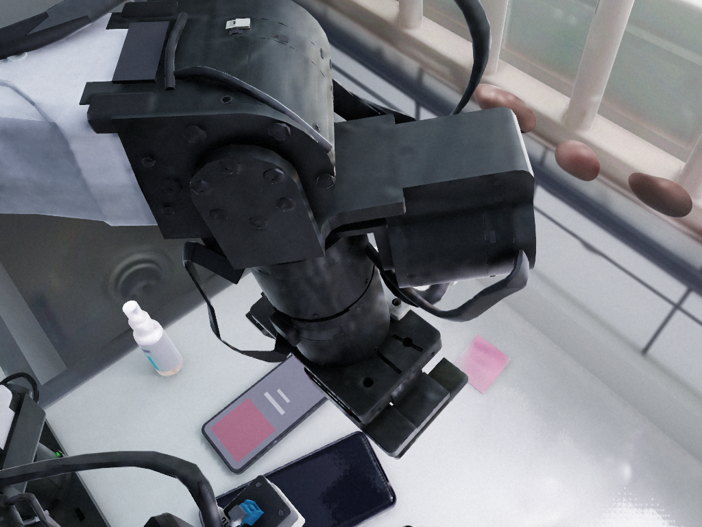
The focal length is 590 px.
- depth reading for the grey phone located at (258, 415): 0.584m
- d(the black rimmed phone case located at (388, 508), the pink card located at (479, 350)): 0.187m
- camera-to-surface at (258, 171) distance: 0.181m
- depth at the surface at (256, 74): 0.181m
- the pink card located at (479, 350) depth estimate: 0.617m
